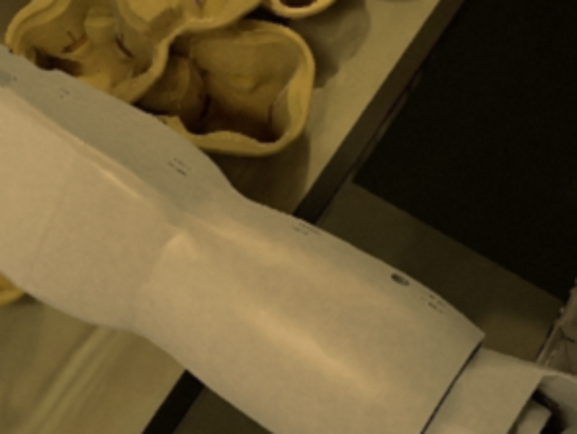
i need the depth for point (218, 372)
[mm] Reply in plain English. The distance from the camera to point (218, 372) is 767mm.
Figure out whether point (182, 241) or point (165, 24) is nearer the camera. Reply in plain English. Of point (165, 24) and point (182, 241), the camera is closer to point (182, 241).
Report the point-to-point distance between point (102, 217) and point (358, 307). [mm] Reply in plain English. The vector from point (102, 217) to point (358, 307) has a length of 137mm.
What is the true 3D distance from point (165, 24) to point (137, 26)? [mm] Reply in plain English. In the real scene, point (165, 24) and point (137, 26) are separated by 20mm, point to point.
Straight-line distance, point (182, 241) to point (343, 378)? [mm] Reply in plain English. The direct distance between point (182, 241) and point (343, 378) works out to 107mm.
